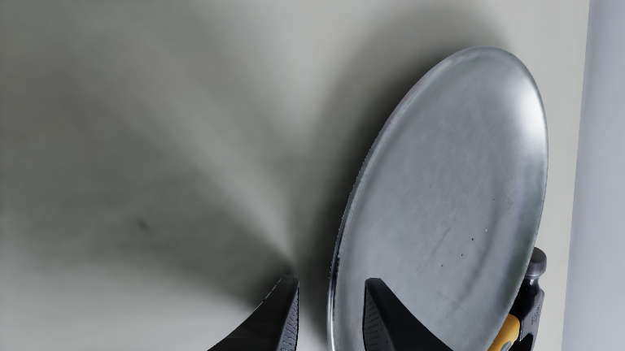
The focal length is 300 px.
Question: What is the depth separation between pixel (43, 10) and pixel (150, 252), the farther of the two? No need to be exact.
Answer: 0.02 metres.

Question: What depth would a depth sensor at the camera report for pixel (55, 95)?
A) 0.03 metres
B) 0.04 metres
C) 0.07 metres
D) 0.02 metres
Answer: C) 0.07 metres

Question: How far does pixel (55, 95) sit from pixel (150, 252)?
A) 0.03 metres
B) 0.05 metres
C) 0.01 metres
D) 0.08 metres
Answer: B) 0.05 metres

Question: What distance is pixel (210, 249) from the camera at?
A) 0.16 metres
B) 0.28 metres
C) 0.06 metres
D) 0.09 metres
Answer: D) 0.09 metres

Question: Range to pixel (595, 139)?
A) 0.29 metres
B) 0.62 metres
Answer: A) 0.29 metres

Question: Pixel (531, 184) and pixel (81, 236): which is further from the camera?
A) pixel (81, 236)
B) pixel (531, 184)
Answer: B) pixel (531, 184)

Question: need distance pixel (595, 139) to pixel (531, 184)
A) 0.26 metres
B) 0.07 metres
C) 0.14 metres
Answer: C) 0.14 metres

